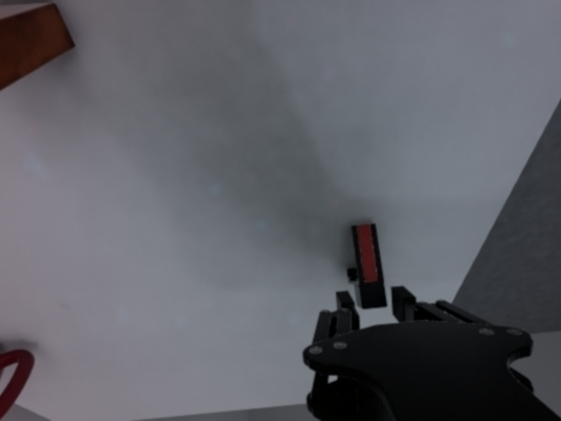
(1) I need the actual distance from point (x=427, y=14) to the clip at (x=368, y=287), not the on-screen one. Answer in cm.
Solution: 14.4
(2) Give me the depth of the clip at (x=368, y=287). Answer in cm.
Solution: 18.7
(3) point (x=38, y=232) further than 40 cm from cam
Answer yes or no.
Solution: no
